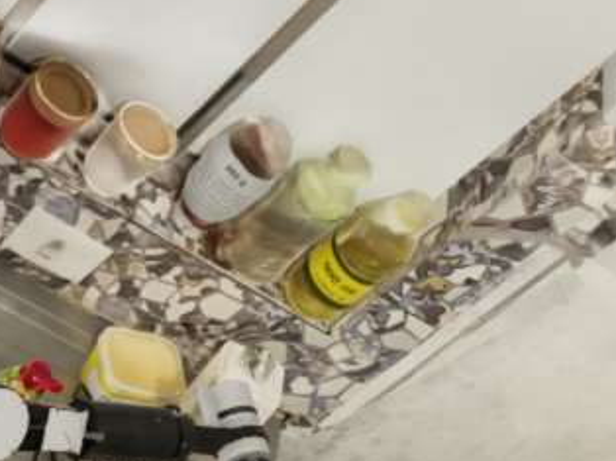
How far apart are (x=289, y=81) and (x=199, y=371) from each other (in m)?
0.46

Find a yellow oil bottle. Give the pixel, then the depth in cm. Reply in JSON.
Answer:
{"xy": [361, 246], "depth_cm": 228.8}

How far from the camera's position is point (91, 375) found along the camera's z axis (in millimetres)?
2360

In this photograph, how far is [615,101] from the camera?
210.9 centimetres

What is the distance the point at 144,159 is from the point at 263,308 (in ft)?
0.94

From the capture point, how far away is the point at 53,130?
218.0 centimetres

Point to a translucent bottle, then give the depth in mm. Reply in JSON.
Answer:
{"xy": [263, 226], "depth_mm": 2318}

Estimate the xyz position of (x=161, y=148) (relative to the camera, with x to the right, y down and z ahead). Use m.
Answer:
(-0.173, -0.097, 2.232)

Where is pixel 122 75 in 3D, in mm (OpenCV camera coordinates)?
(-222, -185, 2259)

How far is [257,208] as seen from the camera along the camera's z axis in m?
2.34

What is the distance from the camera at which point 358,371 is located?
246.0cm

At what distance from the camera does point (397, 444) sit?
257.7cm

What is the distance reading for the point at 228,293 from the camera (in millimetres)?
2375

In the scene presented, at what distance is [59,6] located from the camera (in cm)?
219.2

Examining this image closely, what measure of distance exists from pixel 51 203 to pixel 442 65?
0.50m
